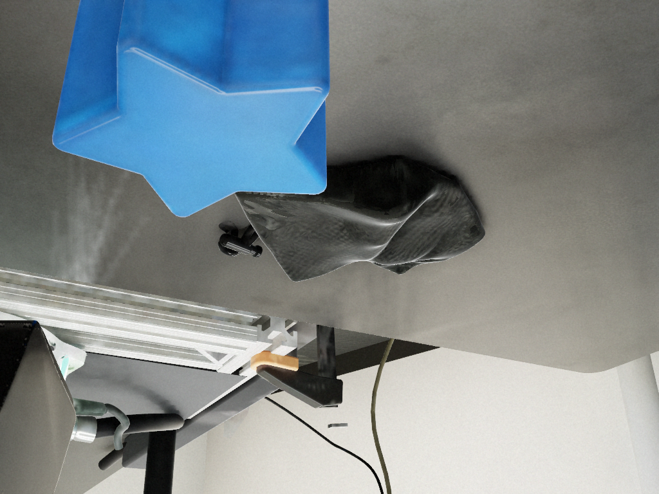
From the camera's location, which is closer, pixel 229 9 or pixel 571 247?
pixel 229 9

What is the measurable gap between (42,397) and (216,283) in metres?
0.422

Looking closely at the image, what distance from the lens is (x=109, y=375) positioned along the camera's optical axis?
0.681 meters

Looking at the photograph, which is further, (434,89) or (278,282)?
(278,282)

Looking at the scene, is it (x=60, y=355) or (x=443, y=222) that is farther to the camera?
(x=60, y=355)

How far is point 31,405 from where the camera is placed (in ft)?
0.284

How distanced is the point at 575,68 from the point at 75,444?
1021 mm

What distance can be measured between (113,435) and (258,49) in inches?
24.95

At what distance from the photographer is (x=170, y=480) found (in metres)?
0.830

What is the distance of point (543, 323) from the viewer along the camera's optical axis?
584 millimetres

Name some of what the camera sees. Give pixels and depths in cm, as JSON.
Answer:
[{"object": "black cloth bag", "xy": [412, 202], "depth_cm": 35.8}]

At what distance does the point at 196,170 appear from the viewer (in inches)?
4.57

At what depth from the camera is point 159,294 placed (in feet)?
1.717

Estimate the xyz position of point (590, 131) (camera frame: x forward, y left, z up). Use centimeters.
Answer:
(35.7, -12.9, 5.7)

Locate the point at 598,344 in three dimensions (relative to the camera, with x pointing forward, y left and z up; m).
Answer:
(0.628, -0.234, -0.085)

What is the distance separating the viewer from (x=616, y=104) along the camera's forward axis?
0.339 m

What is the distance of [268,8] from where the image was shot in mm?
106

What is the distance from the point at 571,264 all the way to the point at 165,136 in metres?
0.425
